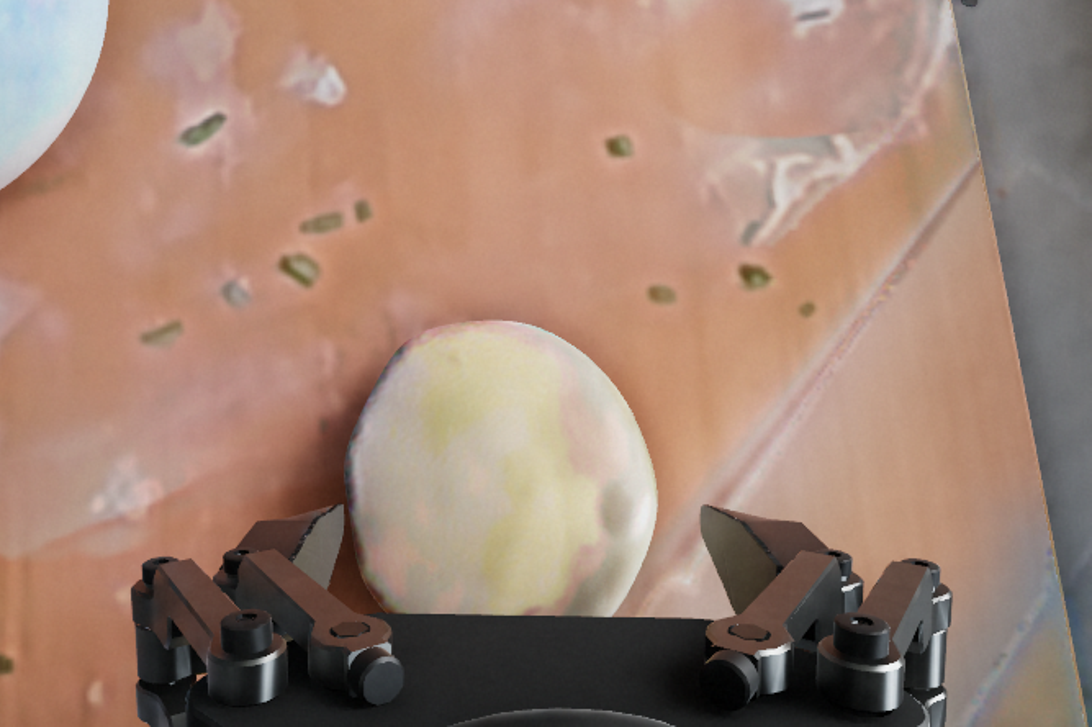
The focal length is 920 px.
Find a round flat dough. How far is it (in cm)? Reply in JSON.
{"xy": [477, 438], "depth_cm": 23.6}
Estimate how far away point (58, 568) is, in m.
0.258
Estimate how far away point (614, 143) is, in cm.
27.7
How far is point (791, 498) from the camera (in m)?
0.257
